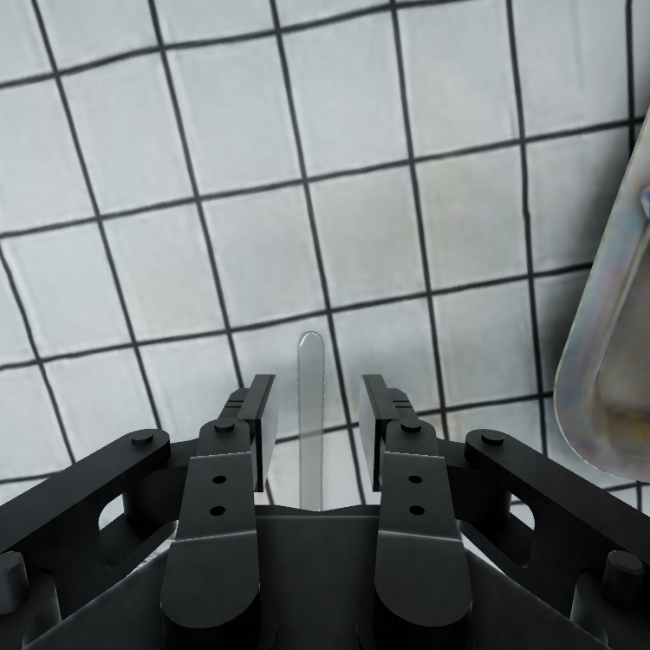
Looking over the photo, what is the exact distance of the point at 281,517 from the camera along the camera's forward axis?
83 mm

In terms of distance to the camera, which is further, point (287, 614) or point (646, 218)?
point (646, 218)

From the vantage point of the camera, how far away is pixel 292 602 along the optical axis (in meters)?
0.065

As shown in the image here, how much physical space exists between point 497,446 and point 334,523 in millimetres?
46

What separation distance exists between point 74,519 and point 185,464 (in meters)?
0.026

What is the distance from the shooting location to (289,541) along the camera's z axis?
7.7cm

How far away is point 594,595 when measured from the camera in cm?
7.4

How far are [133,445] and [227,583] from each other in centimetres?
5.7

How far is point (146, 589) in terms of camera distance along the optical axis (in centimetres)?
6.7

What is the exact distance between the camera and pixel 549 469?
9.7 cm

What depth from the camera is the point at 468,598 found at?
2.18 inches

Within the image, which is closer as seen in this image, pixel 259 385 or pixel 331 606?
pixel 331 606

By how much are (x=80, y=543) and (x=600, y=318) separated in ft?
0.531

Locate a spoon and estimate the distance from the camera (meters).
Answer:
(315,430), 0.177 meters

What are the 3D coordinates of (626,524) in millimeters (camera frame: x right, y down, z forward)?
(52, 35, 80)

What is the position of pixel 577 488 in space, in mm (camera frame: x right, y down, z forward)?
(50, 32, 90)

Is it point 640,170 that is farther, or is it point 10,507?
point 640,170

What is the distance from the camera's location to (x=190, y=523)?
0.072m
